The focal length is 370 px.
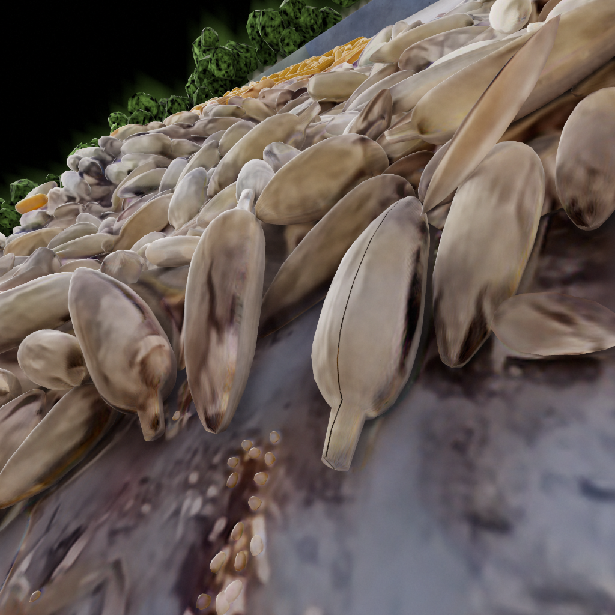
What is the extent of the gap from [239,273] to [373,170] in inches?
7.80

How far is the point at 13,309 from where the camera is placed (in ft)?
1.465

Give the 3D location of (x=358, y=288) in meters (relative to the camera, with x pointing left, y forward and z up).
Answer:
(-0.032, 0.231, 0.012)

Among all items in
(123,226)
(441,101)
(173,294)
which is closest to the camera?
(441,101)

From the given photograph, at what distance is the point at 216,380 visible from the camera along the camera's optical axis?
10.62 inches

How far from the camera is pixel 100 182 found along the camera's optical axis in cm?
111.7

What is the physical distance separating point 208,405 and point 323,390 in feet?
0.313

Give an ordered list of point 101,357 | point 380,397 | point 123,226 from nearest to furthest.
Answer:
1. point 380,397
2. point 101,357
3. point 123,226

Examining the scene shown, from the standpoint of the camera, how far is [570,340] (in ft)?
0.635

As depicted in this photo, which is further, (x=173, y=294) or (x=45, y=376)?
(x=173, y=294)

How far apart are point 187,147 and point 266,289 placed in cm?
81.7

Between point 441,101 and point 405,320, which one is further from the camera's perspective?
point 441,101

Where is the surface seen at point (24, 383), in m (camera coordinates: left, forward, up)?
(0.349, 0.456, -0.094)

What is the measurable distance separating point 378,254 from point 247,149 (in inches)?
18.07

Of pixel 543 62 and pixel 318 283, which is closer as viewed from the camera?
pixel 543 62

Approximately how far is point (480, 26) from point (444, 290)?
683 millimetres

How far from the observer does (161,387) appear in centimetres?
32.6

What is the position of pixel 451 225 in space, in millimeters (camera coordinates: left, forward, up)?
(-100, 256, 57)

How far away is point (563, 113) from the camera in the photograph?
34.3 cm

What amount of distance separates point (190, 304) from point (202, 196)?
1.746 ft

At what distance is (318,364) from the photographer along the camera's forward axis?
0.221 m

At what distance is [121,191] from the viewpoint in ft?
2.959

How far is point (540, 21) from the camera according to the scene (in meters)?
0.541
